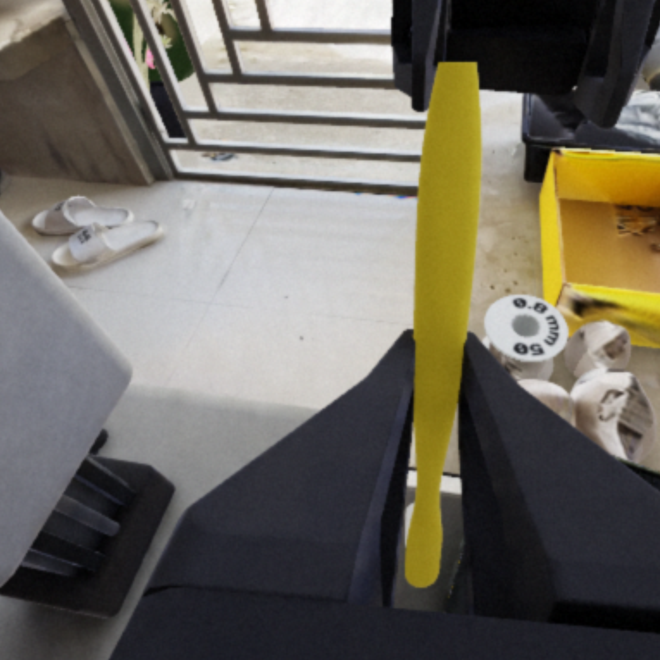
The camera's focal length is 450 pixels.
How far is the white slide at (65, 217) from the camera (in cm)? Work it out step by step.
Actual size: about 24.7 cm
Endpoints: (31, 223), (120, 208)
Size in the image = sqrt((120 - 31)^2 + (223 - 208)^2) = 90 px
Distance = focal length * actual size / size in the image = 450 * 24.7 / 90 = 123.5 cm
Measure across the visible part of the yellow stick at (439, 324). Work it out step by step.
Actual size: about 1.2 cm
Endpoints: (413, 322), (466, 326)
Size in the image = sqrt((466 - 413)^2 + (326 - 322)^2) = 53 px
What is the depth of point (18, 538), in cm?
26.7
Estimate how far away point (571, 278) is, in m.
0.383
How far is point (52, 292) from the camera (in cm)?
27.3
